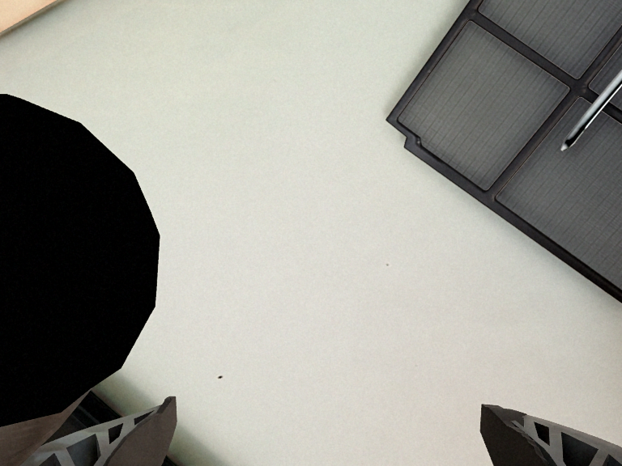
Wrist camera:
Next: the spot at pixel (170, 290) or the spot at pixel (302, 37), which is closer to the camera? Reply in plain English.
The nearer to the camera, of the spot at pixel (170, 290) and the spot at pixel (302, 37), is the spot at pixel (302, 37).

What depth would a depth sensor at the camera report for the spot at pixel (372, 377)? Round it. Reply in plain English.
The depth of the spot at pixel (372, 377) is 0.42 m.

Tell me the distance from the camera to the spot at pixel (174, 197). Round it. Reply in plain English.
The range from the camera to the spot at pixel (174, 197) is 0.43 m.

